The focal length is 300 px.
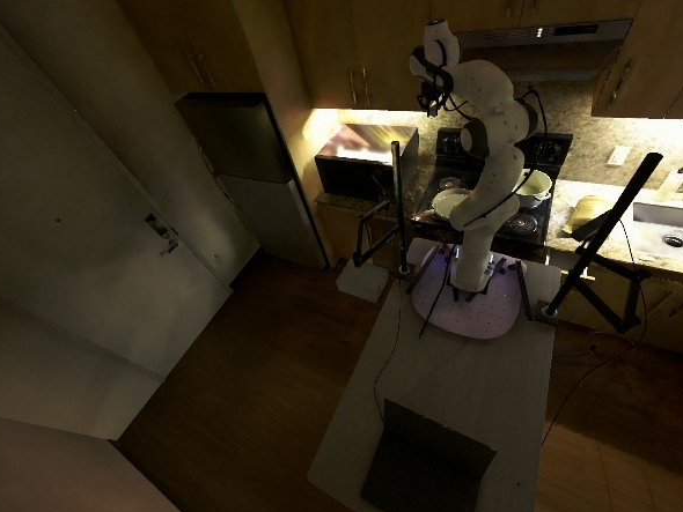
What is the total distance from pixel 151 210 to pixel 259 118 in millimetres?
1085

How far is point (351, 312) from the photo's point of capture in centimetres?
267.2

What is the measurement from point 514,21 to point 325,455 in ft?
6.32

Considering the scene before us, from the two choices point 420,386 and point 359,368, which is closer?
point 420,386

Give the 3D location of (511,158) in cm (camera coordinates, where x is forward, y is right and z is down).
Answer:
(89.8, 49.6, -28.5)

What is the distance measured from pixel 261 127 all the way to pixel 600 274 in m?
2.15

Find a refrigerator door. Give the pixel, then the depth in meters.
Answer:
(242, 126), 1.884 meters

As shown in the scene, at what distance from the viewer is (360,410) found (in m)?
1.17

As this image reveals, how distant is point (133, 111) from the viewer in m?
1.92

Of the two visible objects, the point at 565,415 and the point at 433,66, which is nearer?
the point at 433,66

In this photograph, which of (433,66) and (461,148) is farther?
(461,148)

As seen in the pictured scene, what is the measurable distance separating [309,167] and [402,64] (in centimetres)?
91.3

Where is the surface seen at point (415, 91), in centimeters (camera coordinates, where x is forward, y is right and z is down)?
(172.4, 41.3, -92.9)

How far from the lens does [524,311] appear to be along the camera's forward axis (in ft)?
4.18

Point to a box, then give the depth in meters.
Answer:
(369,283), 2.655 meters

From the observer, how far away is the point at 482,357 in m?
1.21

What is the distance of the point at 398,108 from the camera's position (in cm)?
183.9

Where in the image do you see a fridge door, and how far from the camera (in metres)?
[271,217], 2.586 metres

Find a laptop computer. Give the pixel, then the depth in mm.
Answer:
(424, 475), 996 mm

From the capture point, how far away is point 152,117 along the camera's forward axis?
2025 mm

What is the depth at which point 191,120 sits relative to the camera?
6.824ft

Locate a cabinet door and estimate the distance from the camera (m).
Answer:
(314, 29), 1.712 m
